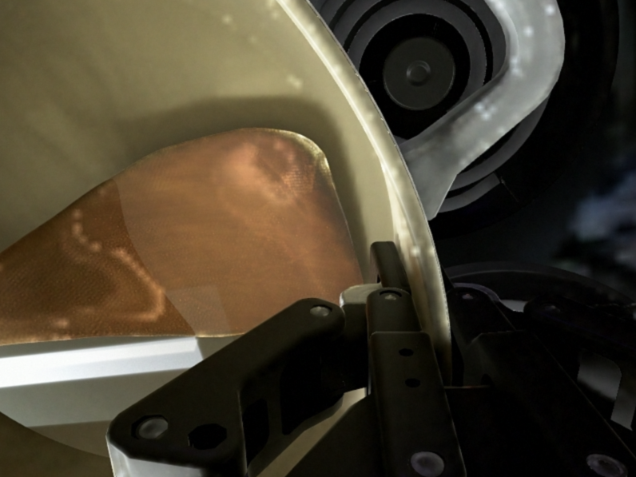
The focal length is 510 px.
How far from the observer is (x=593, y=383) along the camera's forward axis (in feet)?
0.396

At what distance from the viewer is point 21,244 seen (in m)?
0.181

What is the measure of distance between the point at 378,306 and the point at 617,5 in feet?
0.697

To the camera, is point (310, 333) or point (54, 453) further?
point (54, 453)

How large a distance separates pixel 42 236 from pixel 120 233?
0.026 meters

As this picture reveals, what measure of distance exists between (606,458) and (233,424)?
0.057 m

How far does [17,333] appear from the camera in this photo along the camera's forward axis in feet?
0.590

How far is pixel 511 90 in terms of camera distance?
0.085 metres

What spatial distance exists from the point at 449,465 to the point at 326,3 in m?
0.231

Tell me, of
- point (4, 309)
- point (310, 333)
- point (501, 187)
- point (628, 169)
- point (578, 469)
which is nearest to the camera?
point (578, 469)

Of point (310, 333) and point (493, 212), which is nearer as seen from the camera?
point (310, 333)

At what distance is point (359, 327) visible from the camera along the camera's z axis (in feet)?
0.407

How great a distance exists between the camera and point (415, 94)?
25.8 centimetres

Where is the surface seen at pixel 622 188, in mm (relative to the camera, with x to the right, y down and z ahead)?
(158, -26, 265)

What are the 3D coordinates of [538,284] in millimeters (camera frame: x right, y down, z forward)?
(136, 29, 314)

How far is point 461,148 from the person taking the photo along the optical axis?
0.294ft

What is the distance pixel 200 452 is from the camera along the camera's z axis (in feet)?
0.261

